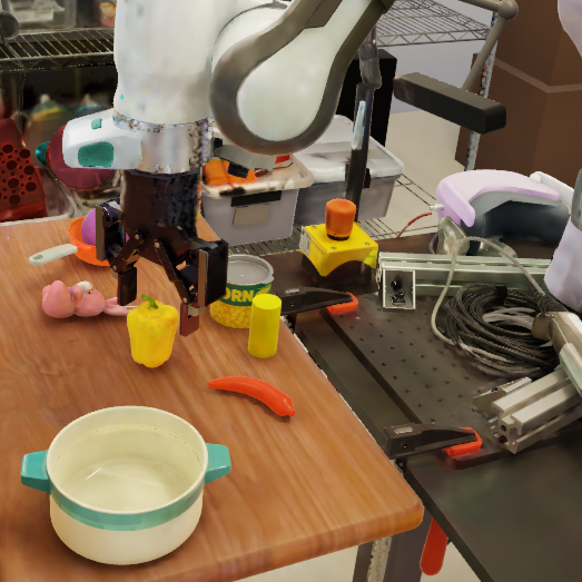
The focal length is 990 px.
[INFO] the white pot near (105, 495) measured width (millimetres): 132
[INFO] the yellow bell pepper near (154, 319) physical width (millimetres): 48
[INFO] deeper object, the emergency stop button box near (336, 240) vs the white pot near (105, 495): emergency stop button box
